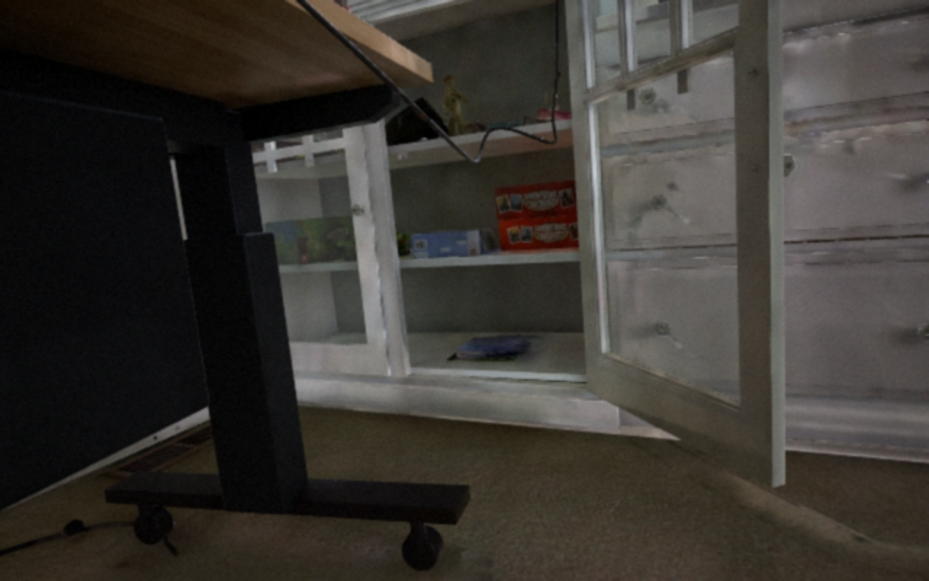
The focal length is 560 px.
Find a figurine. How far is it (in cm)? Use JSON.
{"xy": [449, 108], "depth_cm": 149.8}
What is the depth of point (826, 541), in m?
0.809
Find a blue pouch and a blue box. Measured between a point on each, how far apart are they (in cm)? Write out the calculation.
Blue pouch: at (485, 349), depth ≈ 152.2 cm
Blue box: at (439, 246), depth ≈ 141.0 cm
Gap across the image ≈ 29.6 cm
Depth gap = 152.2 - 141.0 = 11.2 cm
Distance = √(gap across the image² + depth gap²) = √(29.6² + 11.2²) = 31.6 cm
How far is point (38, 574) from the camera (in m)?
0.897
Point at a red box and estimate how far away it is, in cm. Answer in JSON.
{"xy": [531, 202], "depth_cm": 140.0}
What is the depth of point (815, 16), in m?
0.973
